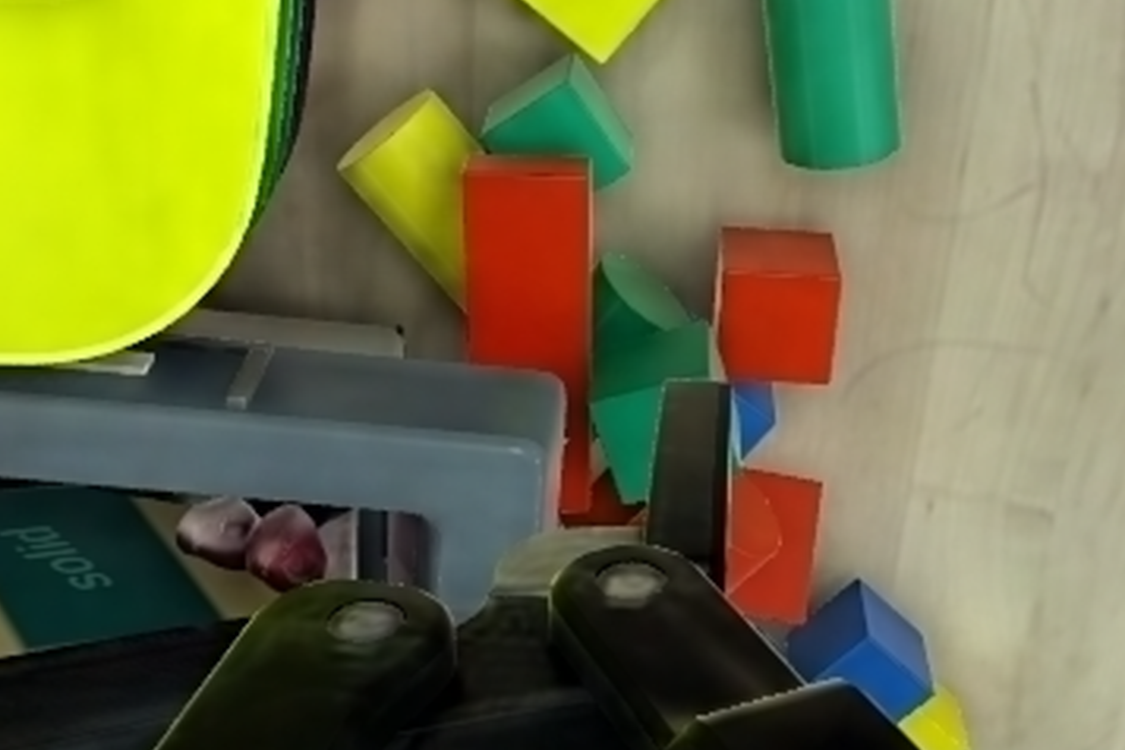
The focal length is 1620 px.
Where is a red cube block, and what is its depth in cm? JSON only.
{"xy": [751, 329], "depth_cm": 39.8}
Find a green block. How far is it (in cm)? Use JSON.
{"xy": [543, 102], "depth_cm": 37.5}
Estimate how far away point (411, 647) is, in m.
0.11
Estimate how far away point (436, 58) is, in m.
0.40
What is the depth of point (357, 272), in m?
0.42
